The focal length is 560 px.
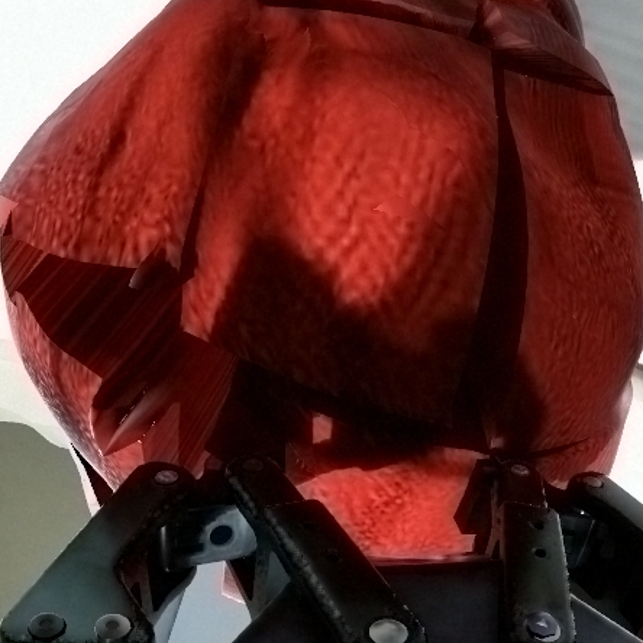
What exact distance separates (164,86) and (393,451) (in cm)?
10.8

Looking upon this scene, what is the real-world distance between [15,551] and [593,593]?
1855 mm

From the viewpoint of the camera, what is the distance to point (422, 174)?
0.118m

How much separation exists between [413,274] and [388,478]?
0.055 metres

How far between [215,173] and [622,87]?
241mm

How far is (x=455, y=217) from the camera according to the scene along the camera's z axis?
0.385ft

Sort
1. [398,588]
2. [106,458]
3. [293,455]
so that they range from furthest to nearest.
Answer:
1. [106,458]
2. [293,455]
3. [398,588]

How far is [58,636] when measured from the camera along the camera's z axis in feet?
0.207

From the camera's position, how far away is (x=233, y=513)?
112 mm

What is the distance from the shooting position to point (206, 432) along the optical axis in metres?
0.207

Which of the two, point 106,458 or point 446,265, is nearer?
point 446,265

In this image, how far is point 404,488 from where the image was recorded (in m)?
0.141

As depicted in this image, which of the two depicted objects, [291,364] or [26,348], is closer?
[291,364]

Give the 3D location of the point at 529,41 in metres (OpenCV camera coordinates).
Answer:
(0.060, -0.081, 0.140)

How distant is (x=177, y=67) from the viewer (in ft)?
0.428

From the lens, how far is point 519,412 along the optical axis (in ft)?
0.445

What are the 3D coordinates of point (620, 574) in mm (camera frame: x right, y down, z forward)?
(70, 53, 105)

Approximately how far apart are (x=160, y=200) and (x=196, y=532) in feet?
0.242

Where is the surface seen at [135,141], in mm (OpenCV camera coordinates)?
(-45, -47, 132)

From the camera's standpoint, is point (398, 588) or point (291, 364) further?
point (291, 364)

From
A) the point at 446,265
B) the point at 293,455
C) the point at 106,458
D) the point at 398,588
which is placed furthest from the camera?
the point at 106,458

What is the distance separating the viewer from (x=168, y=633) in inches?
66.53

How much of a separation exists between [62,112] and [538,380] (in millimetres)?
163
